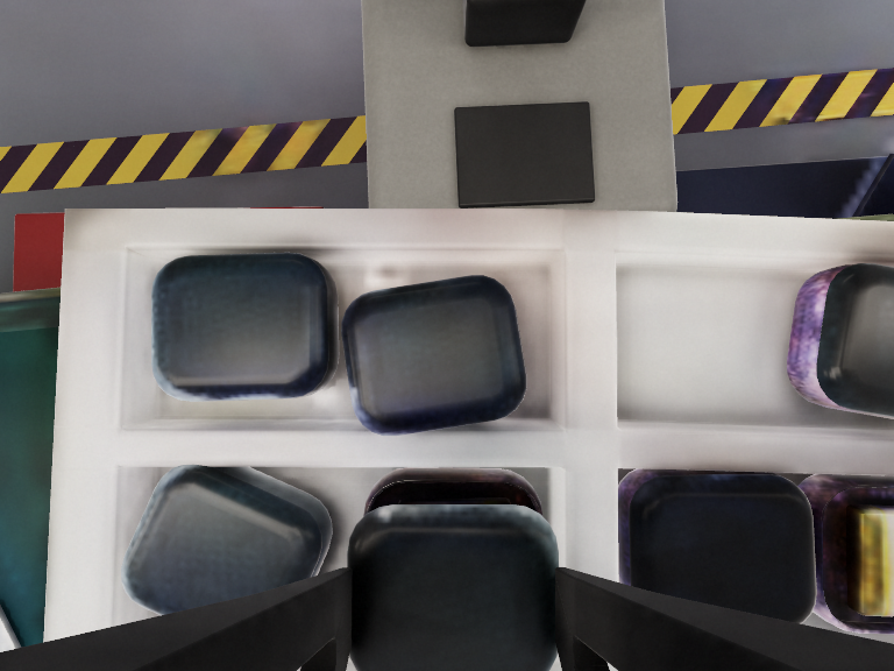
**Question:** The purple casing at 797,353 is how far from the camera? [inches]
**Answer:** Approx. 4.5 inches

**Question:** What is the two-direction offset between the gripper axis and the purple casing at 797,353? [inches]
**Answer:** Right: 3.7 inches / up: 2.1 inches

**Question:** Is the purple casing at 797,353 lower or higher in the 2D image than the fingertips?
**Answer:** Higher

